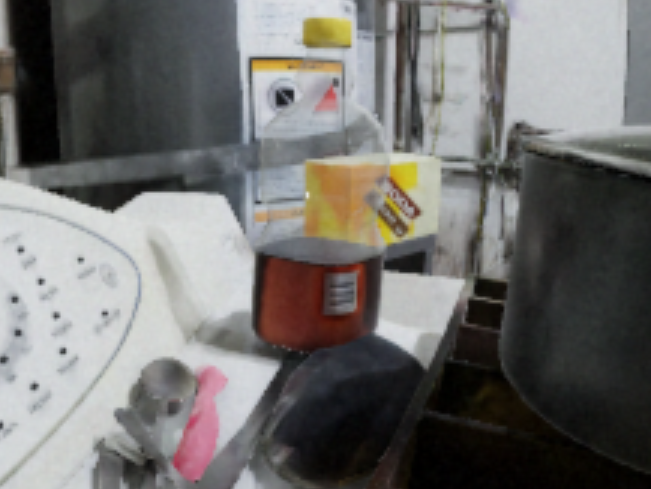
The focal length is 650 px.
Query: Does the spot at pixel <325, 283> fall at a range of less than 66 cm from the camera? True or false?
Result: true
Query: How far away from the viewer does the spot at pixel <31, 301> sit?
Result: 33.7 cm
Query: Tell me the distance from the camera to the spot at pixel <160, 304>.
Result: 47.9 cm
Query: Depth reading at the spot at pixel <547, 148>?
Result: 26.2 cm
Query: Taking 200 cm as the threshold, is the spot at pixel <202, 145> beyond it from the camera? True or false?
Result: false
